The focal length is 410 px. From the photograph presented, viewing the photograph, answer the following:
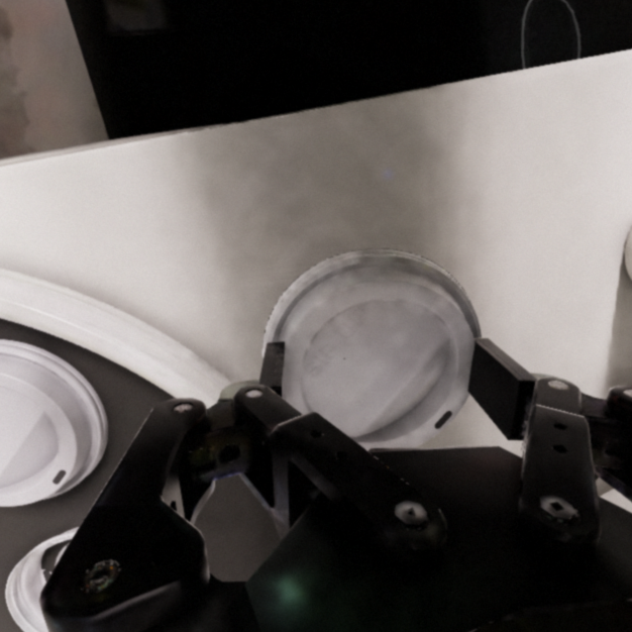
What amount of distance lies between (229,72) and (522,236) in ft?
3.05

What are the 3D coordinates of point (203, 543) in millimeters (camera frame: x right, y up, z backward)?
(-19, -38, -68)

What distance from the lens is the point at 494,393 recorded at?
140 millimetres

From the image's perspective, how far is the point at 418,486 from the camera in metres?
0.08

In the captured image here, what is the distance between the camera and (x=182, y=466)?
0.11m

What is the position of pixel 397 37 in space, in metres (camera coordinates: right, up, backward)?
(0.184, 0.632, -0.931)

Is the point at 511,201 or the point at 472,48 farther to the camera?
the point at 472,48

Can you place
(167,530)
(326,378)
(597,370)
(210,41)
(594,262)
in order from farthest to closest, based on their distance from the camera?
(210,41)
(597,370)
(594,262)
(326,378)
(167,530)

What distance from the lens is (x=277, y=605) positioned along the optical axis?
61 millimetres

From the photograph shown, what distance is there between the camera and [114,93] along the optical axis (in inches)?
36.43

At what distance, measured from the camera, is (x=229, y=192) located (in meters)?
0.20

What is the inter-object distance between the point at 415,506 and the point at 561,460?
3.4 cm

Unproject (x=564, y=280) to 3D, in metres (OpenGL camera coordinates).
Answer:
(0.136, 0.020, -0.224)

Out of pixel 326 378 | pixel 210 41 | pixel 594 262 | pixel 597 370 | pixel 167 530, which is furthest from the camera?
pixel 210 41

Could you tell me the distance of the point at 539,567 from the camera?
66 millimetres

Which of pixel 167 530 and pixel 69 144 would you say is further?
pixel 69 144

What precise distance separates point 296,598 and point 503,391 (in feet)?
0.33

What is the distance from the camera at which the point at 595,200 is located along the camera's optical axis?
0.21 metres

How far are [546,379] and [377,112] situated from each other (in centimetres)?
13.9

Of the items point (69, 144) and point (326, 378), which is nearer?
point (326, 378)

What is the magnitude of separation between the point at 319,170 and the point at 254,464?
0.461ft

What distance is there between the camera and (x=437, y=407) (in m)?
0.16

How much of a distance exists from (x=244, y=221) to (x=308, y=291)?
2.69 inches
